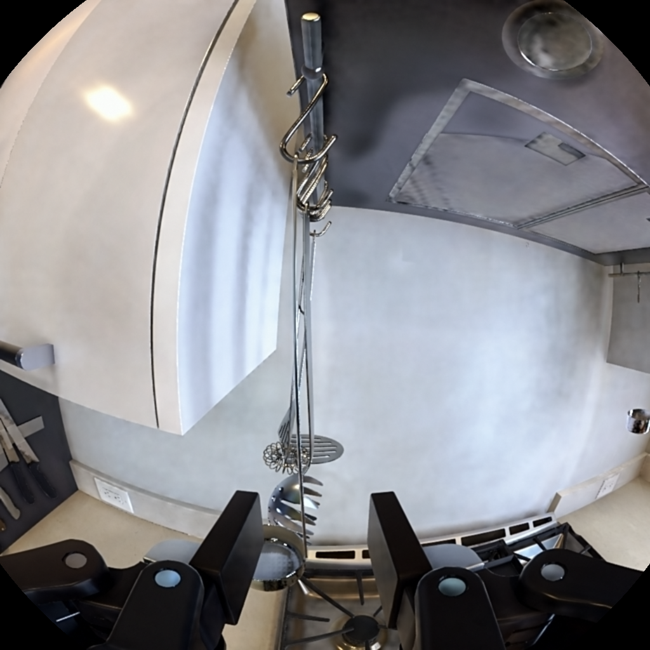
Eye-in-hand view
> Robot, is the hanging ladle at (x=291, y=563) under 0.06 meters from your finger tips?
No.
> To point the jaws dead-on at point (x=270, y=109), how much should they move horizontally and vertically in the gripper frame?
Left 0.061 meters / up 0.330 meters.
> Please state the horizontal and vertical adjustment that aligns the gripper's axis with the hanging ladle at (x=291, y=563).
Left 0.022 meters / down 0.107 meters.
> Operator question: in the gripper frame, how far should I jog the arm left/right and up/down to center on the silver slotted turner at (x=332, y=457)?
Right 0.012 meters / down 0.081 meters.
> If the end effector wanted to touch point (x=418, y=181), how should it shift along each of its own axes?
Right 0.125 meters / up 0.269 meters / forward 0.222 meters.
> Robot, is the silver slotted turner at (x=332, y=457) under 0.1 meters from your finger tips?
No.
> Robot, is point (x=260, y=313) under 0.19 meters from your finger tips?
No.
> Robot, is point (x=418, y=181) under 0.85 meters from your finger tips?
Yes.
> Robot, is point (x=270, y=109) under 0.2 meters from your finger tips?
No.
